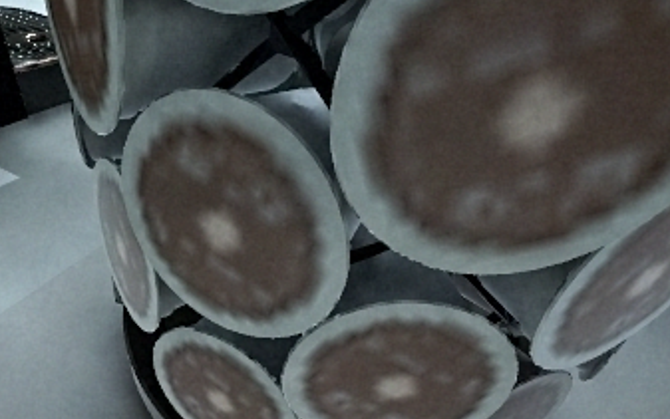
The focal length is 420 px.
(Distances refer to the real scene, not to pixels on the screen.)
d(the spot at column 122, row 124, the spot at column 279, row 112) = 6 cm
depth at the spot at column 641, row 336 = 25 cm
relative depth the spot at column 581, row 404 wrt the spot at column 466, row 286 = 6 cm
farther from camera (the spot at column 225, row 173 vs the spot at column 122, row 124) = the spot at column 122, row 124
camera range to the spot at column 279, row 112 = 8 cm
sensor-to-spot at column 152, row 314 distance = 10 cm
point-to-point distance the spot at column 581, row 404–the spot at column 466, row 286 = 12 cm
